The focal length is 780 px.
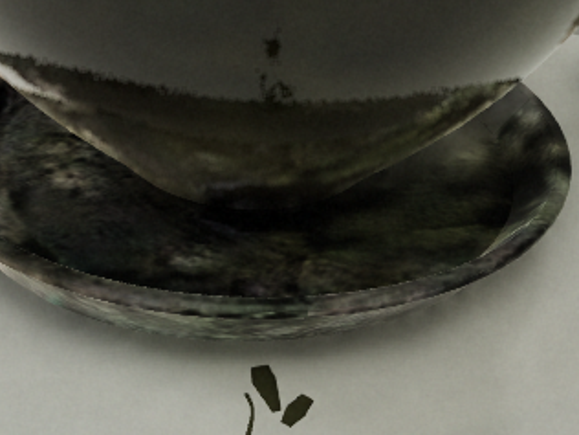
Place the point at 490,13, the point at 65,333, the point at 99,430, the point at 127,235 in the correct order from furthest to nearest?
the point at 127,235 → the point at 65,333 → the point at 99,430 → the point at 490,13

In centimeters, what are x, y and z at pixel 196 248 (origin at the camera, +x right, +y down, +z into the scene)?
(-2.3, 0.8, 19.2)

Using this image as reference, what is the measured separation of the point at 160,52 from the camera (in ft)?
0.411

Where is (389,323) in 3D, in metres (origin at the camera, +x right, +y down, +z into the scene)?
(0.023, 0.024, 0.181)

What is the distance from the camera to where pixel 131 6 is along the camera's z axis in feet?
0.387

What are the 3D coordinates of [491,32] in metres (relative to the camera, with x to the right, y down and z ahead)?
(0.034, -0.031, 0.131)

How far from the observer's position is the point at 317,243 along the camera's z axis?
0.646 ft

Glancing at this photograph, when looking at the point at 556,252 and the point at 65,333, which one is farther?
the point at 556,252

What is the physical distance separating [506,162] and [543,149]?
14 millimetres

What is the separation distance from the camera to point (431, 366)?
0.171 meters

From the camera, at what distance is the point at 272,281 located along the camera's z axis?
0.184m

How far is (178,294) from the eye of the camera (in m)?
0.156

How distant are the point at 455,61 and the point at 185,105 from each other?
48mm

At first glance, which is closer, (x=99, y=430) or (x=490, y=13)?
(x=490, y=13)

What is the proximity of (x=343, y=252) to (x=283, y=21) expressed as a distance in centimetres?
8.7

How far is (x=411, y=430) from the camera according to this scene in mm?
156

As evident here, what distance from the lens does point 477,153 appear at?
23.9 cm

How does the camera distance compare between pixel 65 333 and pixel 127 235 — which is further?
pixel 127 235

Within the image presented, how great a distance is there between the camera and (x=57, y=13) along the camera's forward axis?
0.125 m

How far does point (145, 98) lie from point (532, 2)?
6.9 centimetres

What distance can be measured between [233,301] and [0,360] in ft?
0.171

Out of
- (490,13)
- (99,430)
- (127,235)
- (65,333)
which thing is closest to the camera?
(490,13)

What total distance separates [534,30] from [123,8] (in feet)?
0.236
